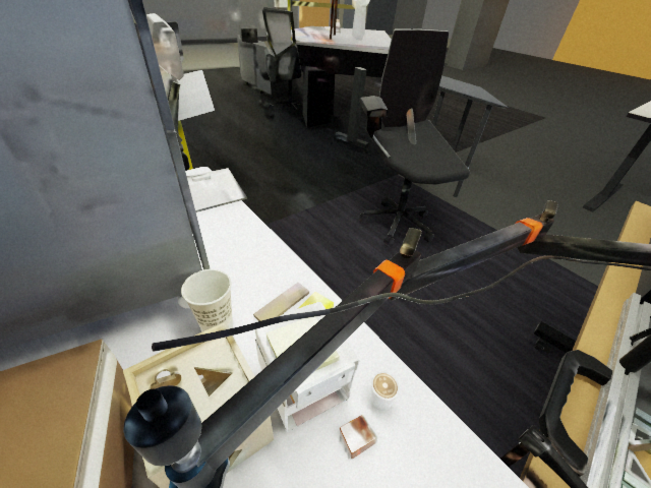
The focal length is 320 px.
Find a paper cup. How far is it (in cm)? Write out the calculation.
Location: (218, 308)
Edges: (188, 302), (230, 297)
Apparent size = √((230 − 188)² + (302 − 297)²) = 42 px
True size ≈ 7.0 cm
Distance from the camera = focal length × true size ÷ apparent size = 320 × 7.0 ÷ 42 = 53.3 cm
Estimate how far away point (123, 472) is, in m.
0.416
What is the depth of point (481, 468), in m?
0.476
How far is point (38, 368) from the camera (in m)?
0.403
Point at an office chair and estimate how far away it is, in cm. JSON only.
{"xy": [419, 169], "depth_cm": 167.8}
